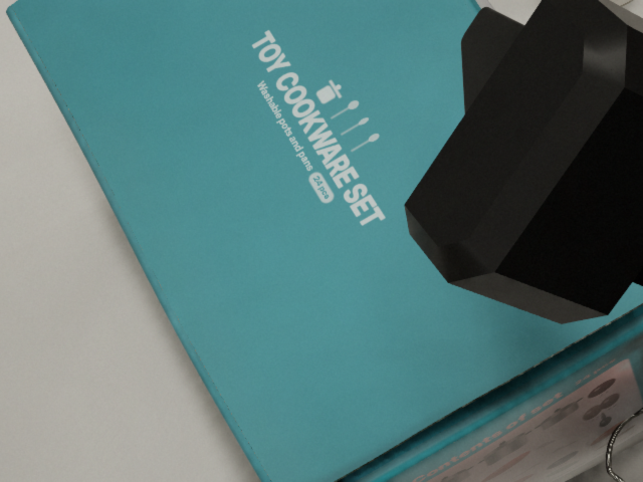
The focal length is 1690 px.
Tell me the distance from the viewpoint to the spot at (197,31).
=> 62.1 cm
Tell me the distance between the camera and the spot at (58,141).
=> 81.2 cm
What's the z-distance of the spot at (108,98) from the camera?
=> 61.9 cm
